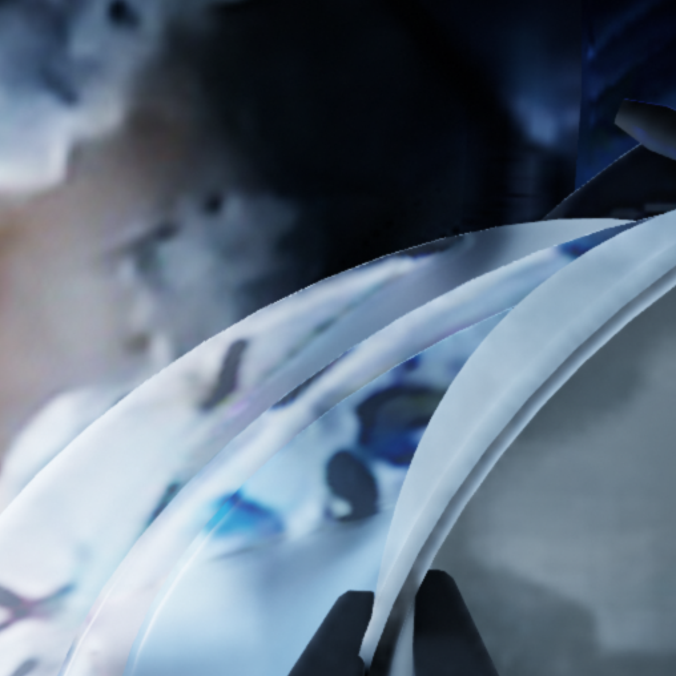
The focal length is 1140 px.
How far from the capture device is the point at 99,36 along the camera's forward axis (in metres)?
0.308

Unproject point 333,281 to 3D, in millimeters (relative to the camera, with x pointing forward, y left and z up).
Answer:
(192, 1, 10)

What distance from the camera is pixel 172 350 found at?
337 millimetres

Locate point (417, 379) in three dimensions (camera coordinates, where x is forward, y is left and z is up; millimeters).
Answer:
(187, -13, -7)

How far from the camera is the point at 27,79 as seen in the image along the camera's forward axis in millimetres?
298

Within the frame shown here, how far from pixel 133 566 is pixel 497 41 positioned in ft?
0.862

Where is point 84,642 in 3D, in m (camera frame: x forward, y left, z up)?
(0.210, 0.045, -0.054)

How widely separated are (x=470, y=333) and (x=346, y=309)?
0.025 metres

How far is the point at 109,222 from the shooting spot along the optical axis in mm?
318

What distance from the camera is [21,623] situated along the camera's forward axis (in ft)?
0.702

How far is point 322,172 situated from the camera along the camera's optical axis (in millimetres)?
360

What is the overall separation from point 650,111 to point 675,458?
87 millimetres

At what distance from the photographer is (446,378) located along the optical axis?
188 millimetres

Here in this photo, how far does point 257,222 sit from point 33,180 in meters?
0.071

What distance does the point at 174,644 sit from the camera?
0.703 ft

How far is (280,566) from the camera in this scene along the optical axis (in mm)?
209

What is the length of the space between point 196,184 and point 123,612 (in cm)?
15.6

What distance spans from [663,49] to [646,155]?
0.196 metres
